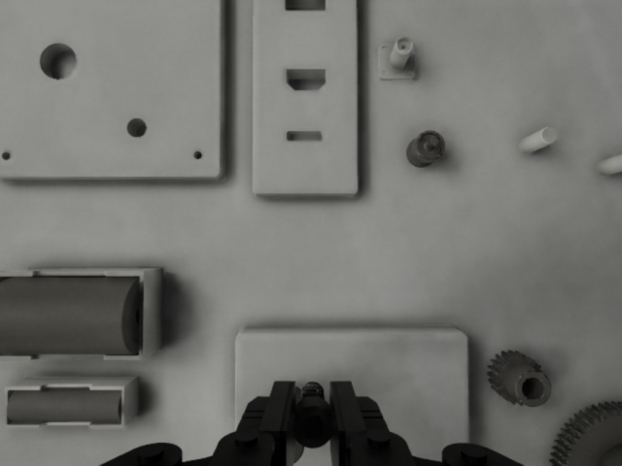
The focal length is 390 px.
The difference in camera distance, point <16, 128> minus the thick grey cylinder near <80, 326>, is three centimetres.
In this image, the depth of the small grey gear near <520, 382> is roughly seventeen centimetres.
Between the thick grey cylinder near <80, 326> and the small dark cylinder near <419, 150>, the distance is sixteen centimetres.
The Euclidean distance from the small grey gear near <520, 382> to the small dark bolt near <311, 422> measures ten centimetres.
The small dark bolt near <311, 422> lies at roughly twelve centimetres from the camera.
